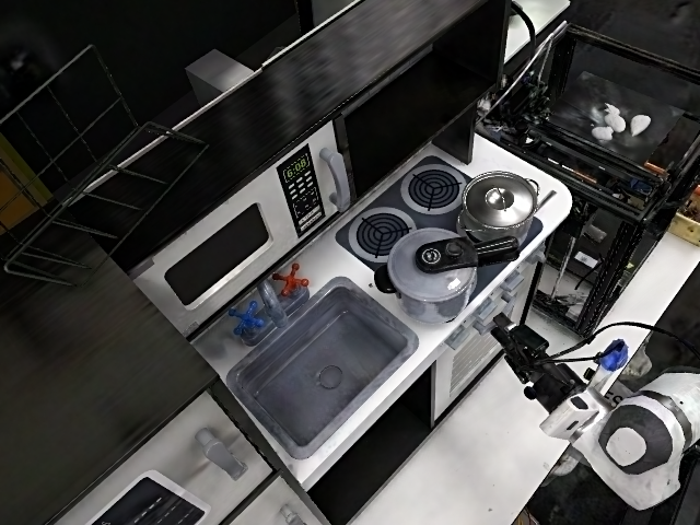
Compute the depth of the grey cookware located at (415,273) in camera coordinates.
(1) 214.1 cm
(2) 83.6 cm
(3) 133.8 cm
2
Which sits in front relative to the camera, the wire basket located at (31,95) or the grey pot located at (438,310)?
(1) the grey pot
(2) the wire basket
2
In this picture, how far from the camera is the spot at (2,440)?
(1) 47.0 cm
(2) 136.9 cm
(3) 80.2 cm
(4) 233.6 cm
1
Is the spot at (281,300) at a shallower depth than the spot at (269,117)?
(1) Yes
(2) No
2
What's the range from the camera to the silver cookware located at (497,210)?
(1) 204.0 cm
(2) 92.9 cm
2
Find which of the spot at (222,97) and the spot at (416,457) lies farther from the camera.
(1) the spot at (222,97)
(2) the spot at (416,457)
2
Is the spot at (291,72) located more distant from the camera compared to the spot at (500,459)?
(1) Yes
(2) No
2
